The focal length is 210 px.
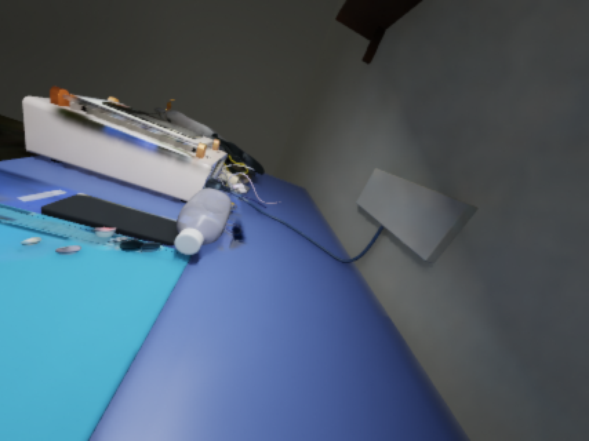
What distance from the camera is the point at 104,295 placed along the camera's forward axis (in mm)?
175

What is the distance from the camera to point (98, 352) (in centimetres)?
14.1

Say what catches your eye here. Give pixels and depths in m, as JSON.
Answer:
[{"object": "power cord", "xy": [217, 185], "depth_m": 0.401}, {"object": "black glove", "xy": [244, 157], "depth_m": 0.665}, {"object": "white machine", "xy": [140, 141], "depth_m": 0.329}, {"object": "clear plastic bottle", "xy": [202, 214], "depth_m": 0.270}]

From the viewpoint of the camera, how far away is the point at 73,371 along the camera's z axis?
0.417 feet

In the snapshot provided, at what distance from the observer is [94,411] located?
0.12 metres

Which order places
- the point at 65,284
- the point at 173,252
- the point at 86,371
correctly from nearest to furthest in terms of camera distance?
1. the point at 86,371
2. the point at 65,284
3. the point at 173,252

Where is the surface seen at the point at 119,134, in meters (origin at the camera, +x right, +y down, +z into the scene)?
(-0.283, -0.140, 0.320)

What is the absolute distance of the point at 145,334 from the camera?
163mm

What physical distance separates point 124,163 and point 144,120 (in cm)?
8.9

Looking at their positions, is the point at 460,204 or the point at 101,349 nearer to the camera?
the point at 101,349

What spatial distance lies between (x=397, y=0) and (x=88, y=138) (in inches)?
32.20

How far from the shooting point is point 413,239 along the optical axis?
32.1cm

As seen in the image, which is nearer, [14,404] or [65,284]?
[14,404]

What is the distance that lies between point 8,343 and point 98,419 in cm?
8.0

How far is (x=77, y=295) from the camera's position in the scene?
0.17 meters

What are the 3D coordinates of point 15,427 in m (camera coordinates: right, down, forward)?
(-0.144, 0.107, 0.101)

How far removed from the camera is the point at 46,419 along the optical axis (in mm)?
107

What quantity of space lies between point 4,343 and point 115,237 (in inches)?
5.18
